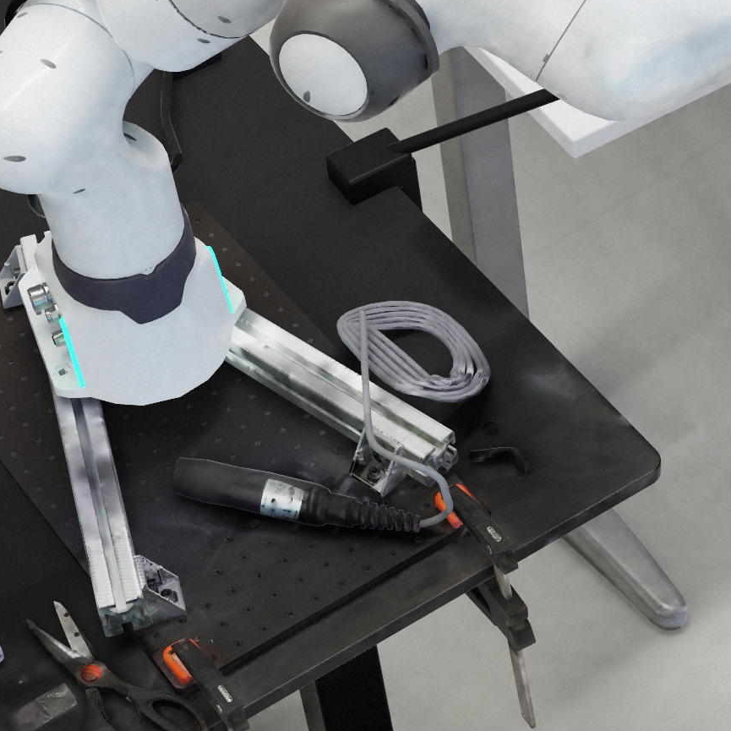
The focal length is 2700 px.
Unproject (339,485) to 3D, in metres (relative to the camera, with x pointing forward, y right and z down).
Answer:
(2.306, -0.022, 0.102)

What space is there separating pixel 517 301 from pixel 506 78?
47.8cm

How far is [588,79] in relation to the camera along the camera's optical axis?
1808mm

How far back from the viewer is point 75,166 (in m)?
2.08

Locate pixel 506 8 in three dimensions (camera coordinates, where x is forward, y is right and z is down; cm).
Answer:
(180.5, 9.4, -23.9)

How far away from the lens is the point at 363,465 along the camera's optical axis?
2306mm

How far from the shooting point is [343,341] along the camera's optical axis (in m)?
2.35

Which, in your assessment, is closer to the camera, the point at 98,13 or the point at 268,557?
the point at 98,13

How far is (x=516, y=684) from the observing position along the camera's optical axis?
7.705 ft

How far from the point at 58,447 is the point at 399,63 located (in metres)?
0.68

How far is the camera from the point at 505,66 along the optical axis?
2.61 metres

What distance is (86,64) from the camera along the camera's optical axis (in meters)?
2.06

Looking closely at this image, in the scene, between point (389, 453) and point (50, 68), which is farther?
point (389, 453)

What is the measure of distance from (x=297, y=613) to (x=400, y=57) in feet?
1.86

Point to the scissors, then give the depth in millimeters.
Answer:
(81, 652), 2224 millimeters

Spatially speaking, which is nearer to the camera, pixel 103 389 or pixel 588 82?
pixel 588 82

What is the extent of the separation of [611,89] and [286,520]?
61.8 centimetres

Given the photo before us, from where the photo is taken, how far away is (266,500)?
226.9 centimetres
